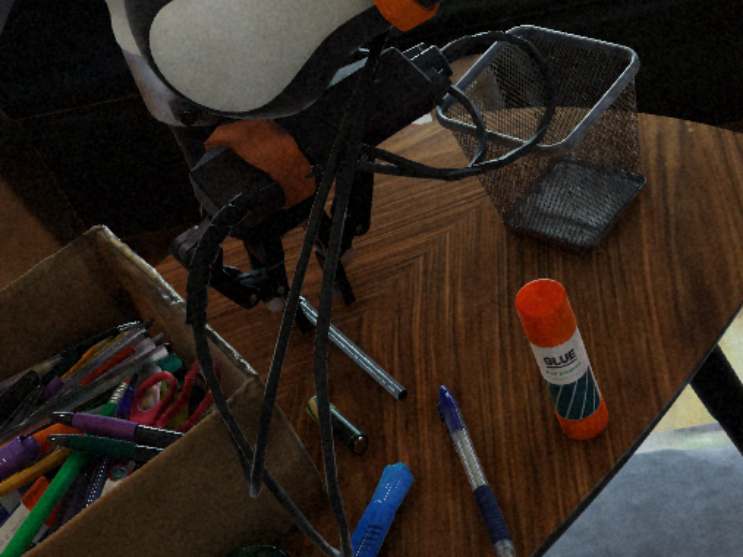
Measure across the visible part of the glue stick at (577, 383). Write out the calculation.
Real size ≈ 2.6 cm
Endpoints: (549, 393), (594, 377)
Apparent size = √((594 − 549)² + (393 − 377)²) = 48 px
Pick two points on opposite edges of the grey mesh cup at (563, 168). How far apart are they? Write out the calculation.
Real size ≈ 13.1 cm
Endpoints: (548, 241), (591, 38)
Apparent size = √((591 − 548)² + (241 − 38)²) = 208 px
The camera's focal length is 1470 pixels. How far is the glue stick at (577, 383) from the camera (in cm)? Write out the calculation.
Distance from the camera = focal length × real size ÷ apparent size = 1470 × 2.6 ÷ 48 = 79.6 cm
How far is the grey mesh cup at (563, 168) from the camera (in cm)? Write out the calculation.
Distance from the camera = focal length × real size ÷ apparent size = 1470 × 13.1 ÷ 208 = 92.6 cm
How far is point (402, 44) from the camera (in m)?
2.22
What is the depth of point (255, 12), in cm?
62.2
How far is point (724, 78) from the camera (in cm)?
226.1
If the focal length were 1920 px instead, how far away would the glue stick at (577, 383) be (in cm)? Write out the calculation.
Distance from the camera = focal length × real size ÷ apparent size = 1920 × 2.6 ÷ 48 = 104.0 cm
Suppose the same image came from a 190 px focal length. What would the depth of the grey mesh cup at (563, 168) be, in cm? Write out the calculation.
Distance from the camera = focal length × real size ÷ apparent size = 190 × 13.1 ÷ 208 = 12.0 cm
